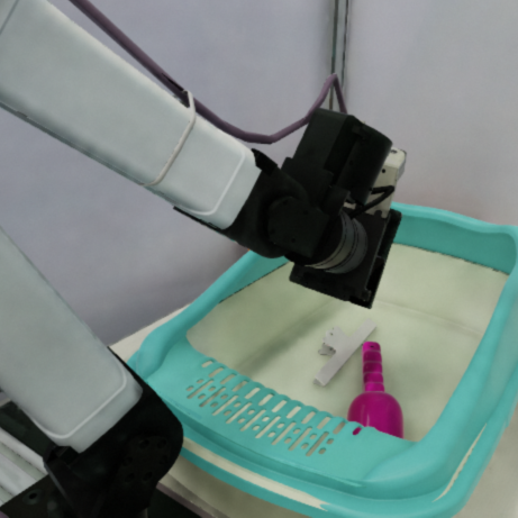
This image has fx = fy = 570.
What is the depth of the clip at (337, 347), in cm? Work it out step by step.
Real size ≈ 4.0 cm
Edges: (325, 337), (350, 358)
Apparent size = √((350 − 325)² + (358 − 337)²) = 33 px
Distance = focal length × real size ÷ apparent size = 570 × 4.0 ÷ 33 = 69.1 cm
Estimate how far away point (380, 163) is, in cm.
45.7
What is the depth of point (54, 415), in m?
0.321
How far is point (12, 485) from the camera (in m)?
0.503
